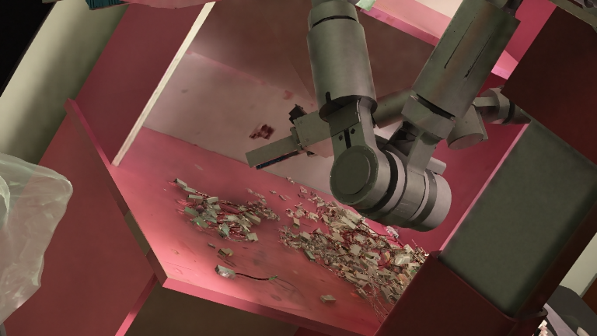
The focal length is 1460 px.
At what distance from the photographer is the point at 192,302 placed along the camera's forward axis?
2.532 metres

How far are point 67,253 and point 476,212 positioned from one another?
65.2 cm

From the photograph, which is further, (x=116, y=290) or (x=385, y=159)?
(x=116, y=290)

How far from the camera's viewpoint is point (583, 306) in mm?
2832

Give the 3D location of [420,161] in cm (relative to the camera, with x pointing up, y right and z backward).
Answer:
(0.7, 12.0, -144.3)

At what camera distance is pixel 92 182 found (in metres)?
2.112

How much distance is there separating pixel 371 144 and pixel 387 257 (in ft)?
3.074

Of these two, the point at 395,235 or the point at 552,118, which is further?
the point at 395,235

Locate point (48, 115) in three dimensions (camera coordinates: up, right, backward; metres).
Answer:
(0.081, -0.387, -2.260)

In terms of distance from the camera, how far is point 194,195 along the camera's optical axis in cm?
209.3

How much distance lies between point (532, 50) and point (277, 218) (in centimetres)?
70.5

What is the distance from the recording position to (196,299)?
253.1cm

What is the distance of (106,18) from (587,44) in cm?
85.1

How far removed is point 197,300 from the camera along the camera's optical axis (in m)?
2.534

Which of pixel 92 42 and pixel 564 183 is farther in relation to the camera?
pixel 92 42

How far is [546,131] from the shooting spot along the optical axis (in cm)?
170.9

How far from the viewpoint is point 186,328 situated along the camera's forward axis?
255.7 centimetres
